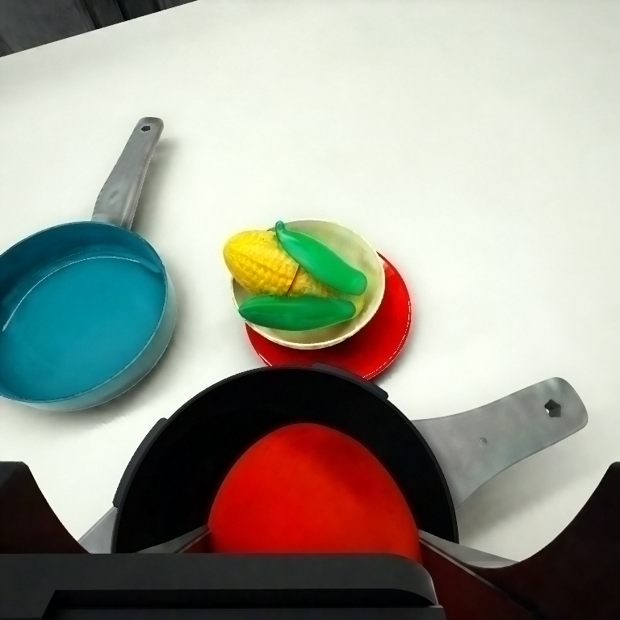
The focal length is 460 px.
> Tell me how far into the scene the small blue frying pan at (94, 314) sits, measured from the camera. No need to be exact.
11 inches
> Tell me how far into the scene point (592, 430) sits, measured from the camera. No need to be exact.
10 inches
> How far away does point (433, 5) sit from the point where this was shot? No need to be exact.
16 inches
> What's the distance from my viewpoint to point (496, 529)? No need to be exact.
9 inches
